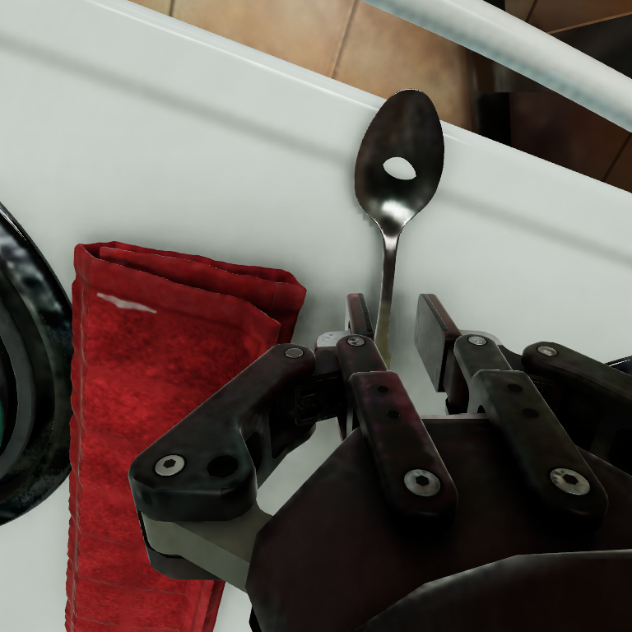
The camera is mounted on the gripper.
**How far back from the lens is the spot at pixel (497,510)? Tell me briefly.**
Around 75 mm.

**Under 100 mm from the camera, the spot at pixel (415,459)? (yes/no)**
yes

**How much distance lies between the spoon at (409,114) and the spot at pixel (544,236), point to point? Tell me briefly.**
Somewhere around 78 mm.

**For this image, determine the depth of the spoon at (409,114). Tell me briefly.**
Approximately 145 mm.

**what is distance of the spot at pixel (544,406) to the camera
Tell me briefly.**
91 mm from the camera.

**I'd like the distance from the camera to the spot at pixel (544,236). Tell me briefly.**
Approximately 177 mm.

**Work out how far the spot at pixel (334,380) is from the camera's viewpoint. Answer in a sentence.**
I'd say 121 mm.

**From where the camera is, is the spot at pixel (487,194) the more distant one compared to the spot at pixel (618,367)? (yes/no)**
no

